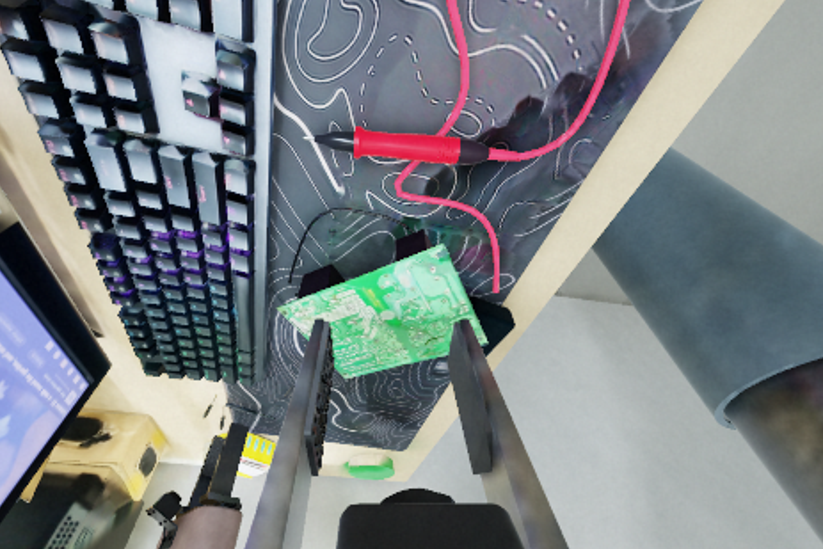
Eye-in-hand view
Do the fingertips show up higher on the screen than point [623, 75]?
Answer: nope
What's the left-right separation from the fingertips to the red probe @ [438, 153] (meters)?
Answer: right by 0.033 m
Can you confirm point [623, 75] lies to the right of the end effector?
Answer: yep
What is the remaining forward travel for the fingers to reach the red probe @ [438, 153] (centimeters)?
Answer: 11.7 cm
